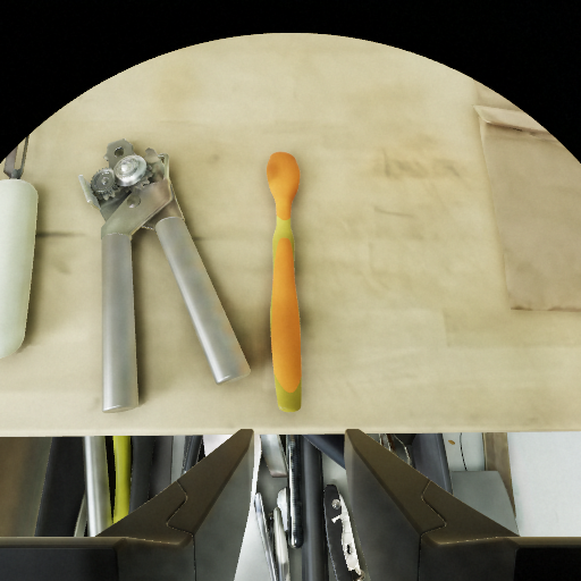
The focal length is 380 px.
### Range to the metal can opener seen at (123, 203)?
Close to 9.2 inches.

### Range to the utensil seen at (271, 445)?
Close to 13.4 inches.

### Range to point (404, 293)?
Close to 8.8 inches.

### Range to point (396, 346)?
Close to 8.4 inches.

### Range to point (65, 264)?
Close to 9.0 inches.

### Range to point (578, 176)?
Close to 9.9 inches.

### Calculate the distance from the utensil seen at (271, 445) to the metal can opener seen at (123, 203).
Roughly 9.3 inches.

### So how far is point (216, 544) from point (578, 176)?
Estimated: 11.8 inches.

